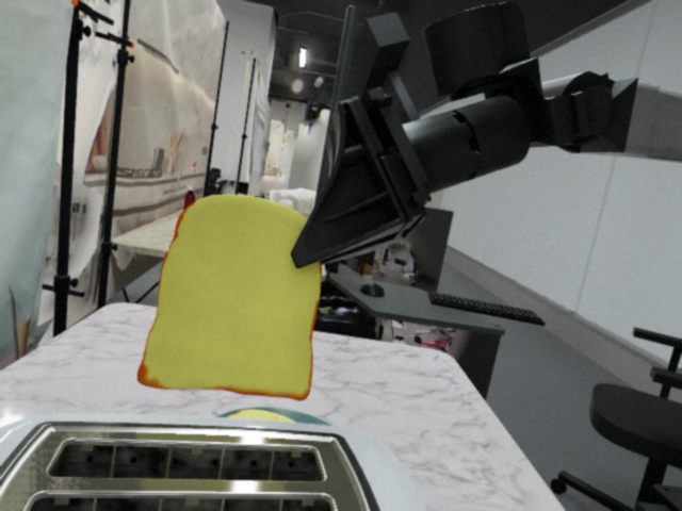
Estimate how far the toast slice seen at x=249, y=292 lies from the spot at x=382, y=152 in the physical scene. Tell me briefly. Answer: Approximately 13.2 cm.
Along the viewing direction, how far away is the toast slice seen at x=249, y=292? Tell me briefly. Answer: Looks like 32.8 cm.
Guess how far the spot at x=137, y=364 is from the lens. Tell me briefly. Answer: Maybe 73.8 cm.
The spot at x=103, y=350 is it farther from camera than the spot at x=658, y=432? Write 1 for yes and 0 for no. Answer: 0
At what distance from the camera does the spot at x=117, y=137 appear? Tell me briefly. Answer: About 138.2 cm from the camera.
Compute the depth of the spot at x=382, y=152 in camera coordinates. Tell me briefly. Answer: Approximately 34.8 cm.
